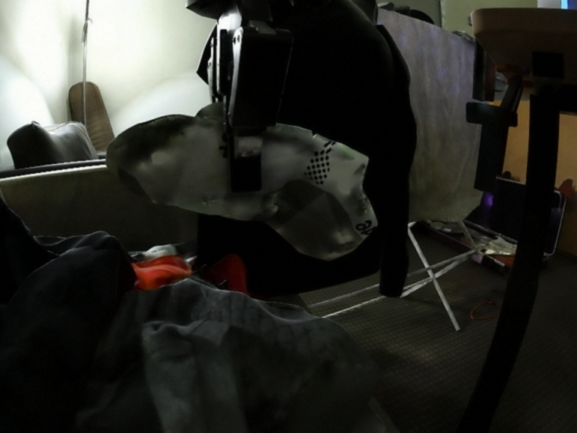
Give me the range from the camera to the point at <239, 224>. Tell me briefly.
Roughly 57.0 centimeters.
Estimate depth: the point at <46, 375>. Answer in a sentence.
It's roughly 19.2 centimeters from the lens.
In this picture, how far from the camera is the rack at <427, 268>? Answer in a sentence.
It's roughly 93.8 centimeters from the lens.
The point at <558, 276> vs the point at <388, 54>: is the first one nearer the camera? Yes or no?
No
